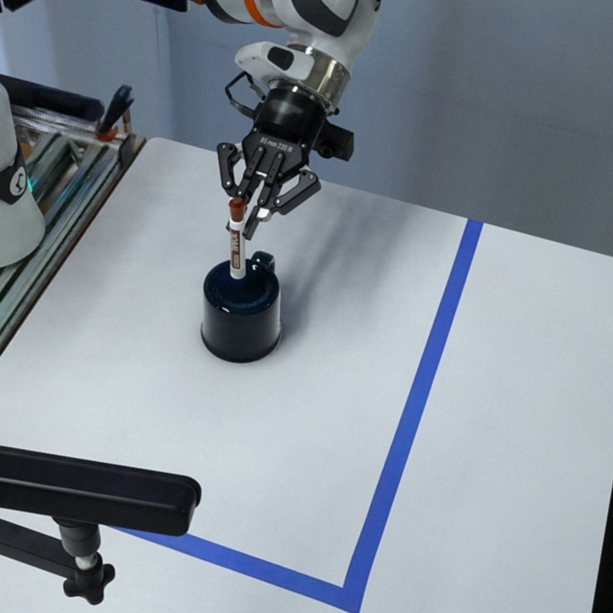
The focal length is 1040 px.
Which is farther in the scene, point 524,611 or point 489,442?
point 489,442

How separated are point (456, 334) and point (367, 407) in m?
0.171

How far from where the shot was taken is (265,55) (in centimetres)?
117.7

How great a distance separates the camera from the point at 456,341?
1361mm

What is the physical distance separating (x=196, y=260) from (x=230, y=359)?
0.182 m

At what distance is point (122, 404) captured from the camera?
126.8 cm

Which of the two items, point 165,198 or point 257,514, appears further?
point 165,198

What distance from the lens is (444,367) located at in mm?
1332

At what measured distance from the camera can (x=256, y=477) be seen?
1.212m

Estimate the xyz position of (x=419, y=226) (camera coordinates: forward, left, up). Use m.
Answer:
(1.497, -0.162, 0.115)

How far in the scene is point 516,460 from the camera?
49.06 inches

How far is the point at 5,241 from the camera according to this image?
132.2 cm

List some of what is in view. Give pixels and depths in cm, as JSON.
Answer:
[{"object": "dark mug", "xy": [231, 321], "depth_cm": 126.3}, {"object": "marker", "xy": [237, 254], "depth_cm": 121.9}]

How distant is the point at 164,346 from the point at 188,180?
1.024 ft

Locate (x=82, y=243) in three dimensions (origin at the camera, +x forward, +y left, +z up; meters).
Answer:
(1.439, 0.308, 0.086)

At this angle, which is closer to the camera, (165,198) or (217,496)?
(217,496)

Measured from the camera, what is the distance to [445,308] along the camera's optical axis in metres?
1.398

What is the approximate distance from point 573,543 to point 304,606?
31.5 centimetres
